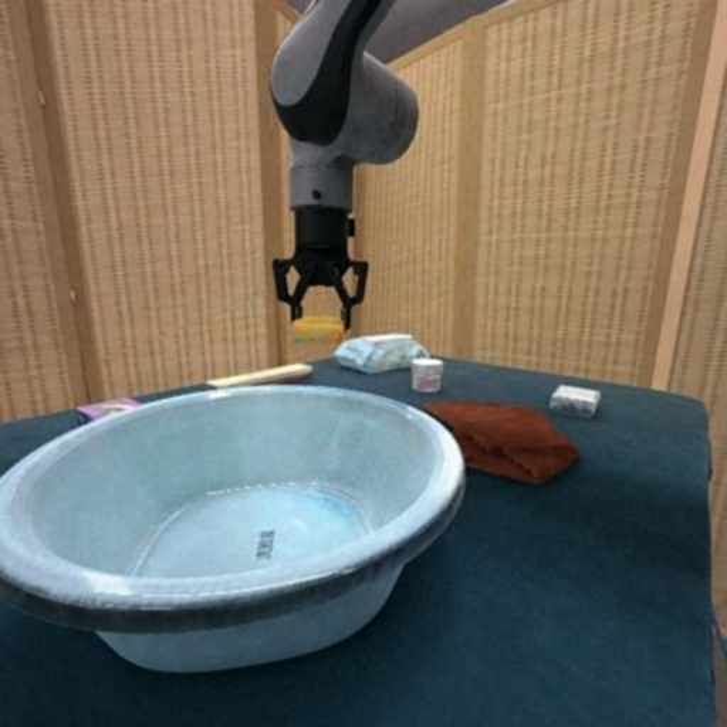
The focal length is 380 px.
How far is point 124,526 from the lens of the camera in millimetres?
255

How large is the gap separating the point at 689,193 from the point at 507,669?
44.90 inches

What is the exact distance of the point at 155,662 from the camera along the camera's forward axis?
0.557ft

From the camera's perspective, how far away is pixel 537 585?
0.769 ft

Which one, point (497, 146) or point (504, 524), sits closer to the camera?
point (504, 524)

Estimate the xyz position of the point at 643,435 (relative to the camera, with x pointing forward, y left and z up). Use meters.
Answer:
(0.467, -0.349, -0.089)

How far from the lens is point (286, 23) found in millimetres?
1018

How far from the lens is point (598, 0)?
3.010ft

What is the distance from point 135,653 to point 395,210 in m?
1.382

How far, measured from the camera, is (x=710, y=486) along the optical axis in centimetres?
95.9

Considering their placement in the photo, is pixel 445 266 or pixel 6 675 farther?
pixel 445 266

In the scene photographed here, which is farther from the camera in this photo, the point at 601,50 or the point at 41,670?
the point at 601,50

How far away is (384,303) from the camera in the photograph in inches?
56.91

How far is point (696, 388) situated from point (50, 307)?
64.47 inches

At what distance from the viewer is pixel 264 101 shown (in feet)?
3.260

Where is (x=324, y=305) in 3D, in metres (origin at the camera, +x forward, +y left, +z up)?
(1.331, 0.138, 0.204)

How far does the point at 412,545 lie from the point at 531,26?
135.5cm
